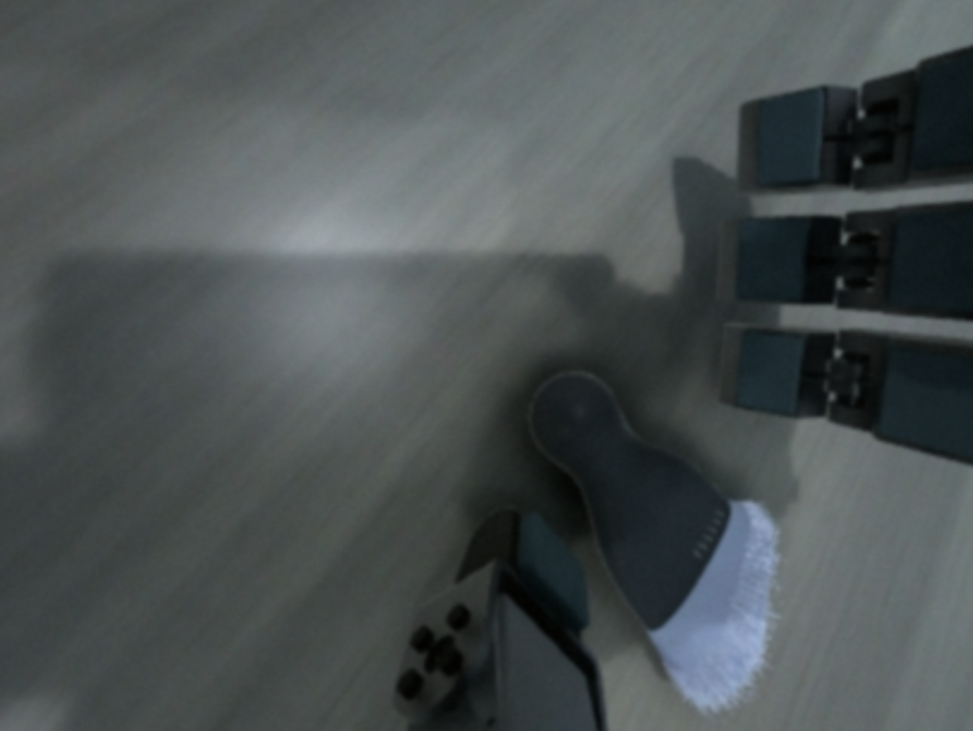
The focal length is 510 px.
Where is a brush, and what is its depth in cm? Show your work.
Pixel: (689, 554)
Edges: (589, 374), (758, 663)
Apparent size = sqrt((758 - 589)**2 + (663 - 374)**2) = 335 px
Physical size ~ 9.1 cm
Depth = focal length * physical size / apparent size = 510 * 9.1 / 335 = 13.9 cm
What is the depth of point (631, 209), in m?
0.159
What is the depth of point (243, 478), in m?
0.106
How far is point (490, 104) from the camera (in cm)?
14.0
